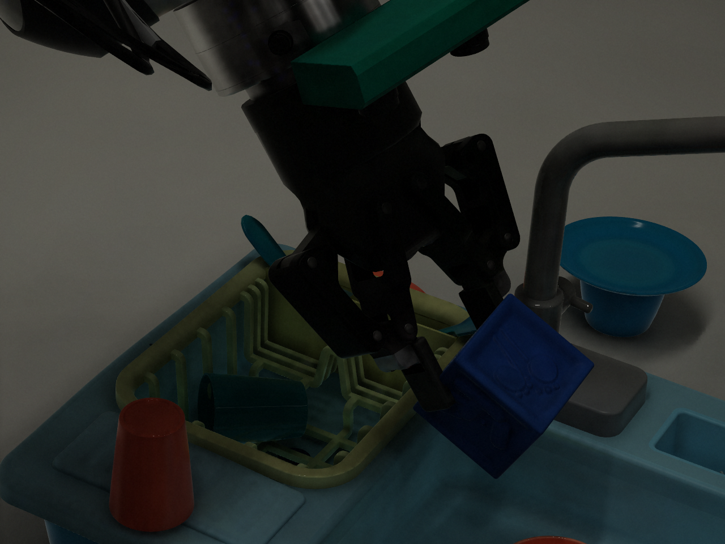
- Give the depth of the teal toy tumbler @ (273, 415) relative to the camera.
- ~1126 mm
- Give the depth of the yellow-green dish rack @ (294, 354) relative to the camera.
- ~1188 mm
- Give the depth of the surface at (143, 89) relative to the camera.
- ~1579 mm
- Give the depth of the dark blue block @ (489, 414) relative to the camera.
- ~992 mm
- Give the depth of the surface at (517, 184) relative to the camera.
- ~1491 mm
